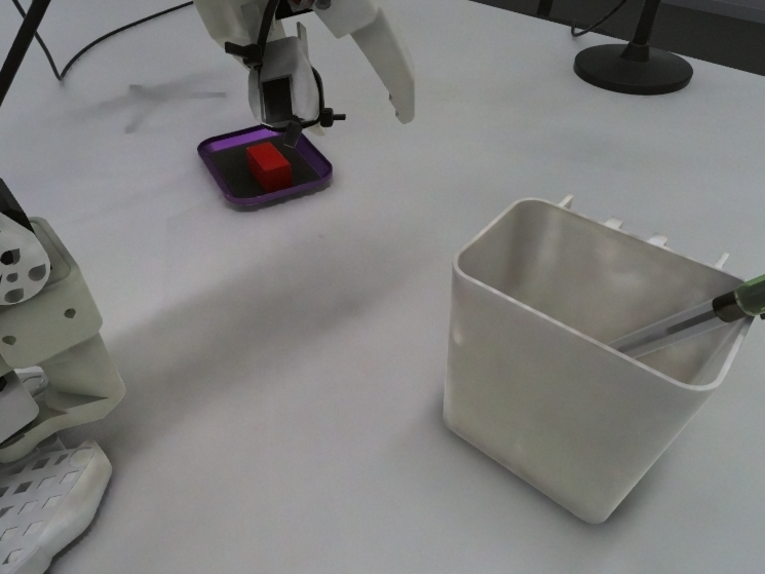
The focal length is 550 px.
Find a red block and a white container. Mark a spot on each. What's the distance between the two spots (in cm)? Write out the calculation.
Red block: at (278, 179), depth ~ 40.5 cm
White container: at (581, 296), depth ~ 23.4 cm
Difference in the image plane ~ 17.1 cm
Depth difference = 40.5 - 23.4 = 17.1 cm
Straight-line distance = sqrt(difference in the image plane**2 + depth difference**2) = sqrt(17.1**2 + 17.1**2) = 24.2 cm
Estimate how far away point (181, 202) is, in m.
0.409
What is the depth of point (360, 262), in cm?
35.2
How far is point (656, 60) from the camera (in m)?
0.540
